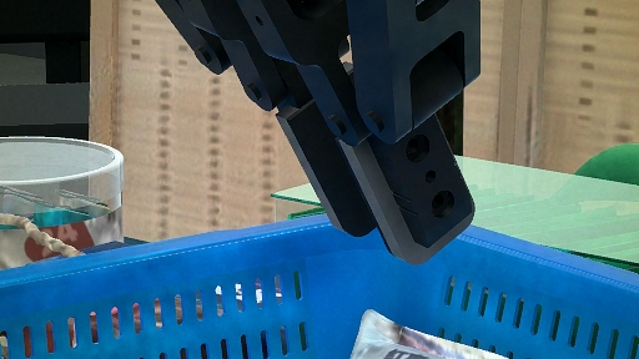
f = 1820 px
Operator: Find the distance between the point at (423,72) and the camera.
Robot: 0.37 meters
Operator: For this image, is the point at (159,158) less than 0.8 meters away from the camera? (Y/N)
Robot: N
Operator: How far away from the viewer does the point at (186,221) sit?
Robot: 1.76 meters
